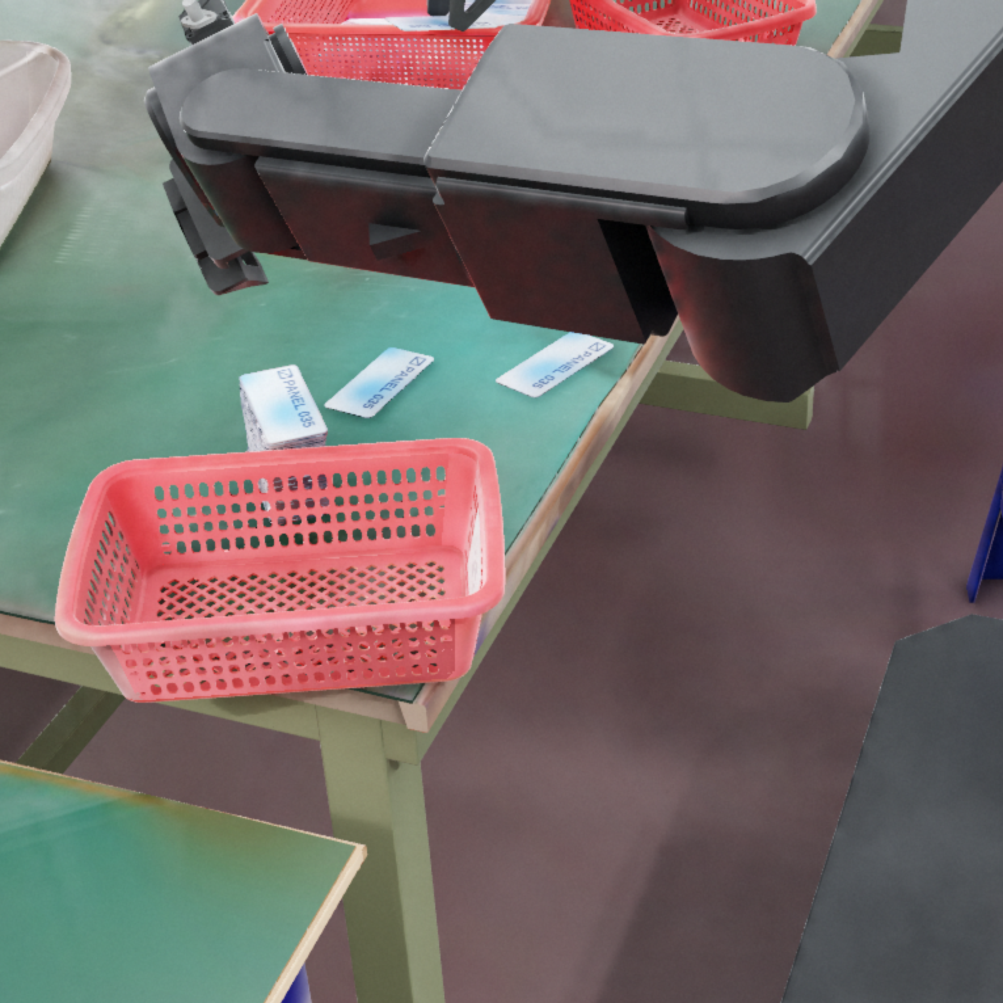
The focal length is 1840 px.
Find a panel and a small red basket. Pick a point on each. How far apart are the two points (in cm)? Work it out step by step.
Panel: pixel (369, 391), depth ≈ 119.7 cm
Small red basket: pixel (476, 527), depth ≈ 99.3 cm
Gap across the image ≈ 11.5 cm
Depth gap = 119.7 − 99.3 = 20.4 cm
Total distance = √(gap across the image² + depth gap²) = √(11.5² + 20.4²) = 23.4 cm
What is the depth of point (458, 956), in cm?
176.5
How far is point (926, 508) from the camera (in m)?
2.332
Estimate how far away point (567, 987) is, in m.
1.727
